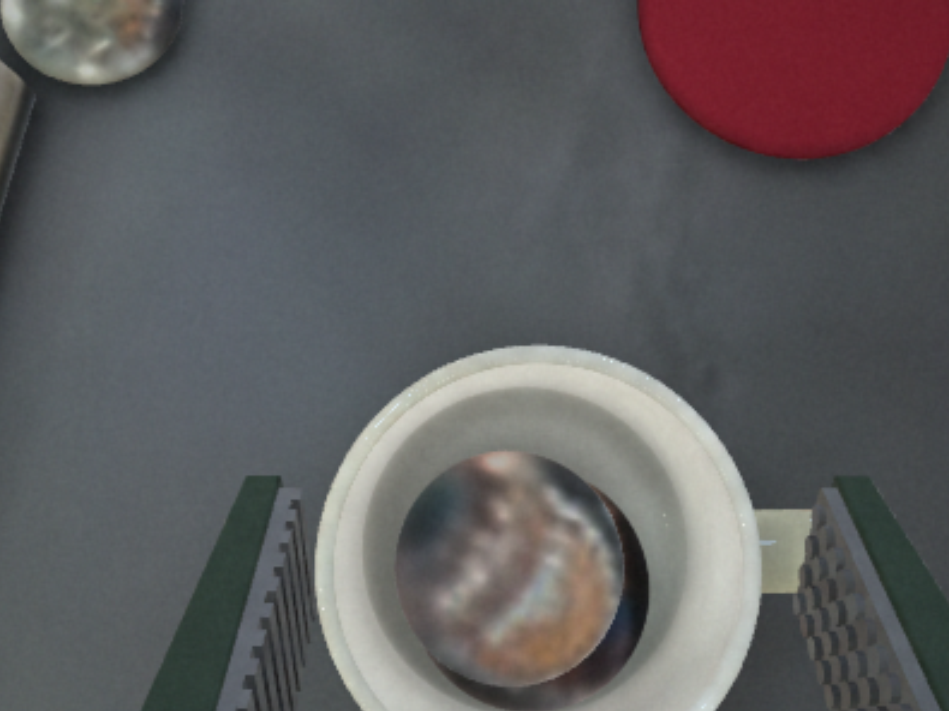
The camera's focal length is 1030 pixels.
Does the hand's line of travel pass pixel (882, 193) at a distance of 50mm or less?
no

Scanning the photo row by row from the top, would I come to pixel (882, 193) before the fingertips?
yes

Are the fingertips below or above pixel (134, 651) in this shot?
above

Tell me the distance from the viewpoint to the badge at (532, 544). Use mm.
249

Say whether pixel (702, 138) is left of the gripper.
no

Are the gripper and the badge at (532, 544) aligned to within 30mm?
no

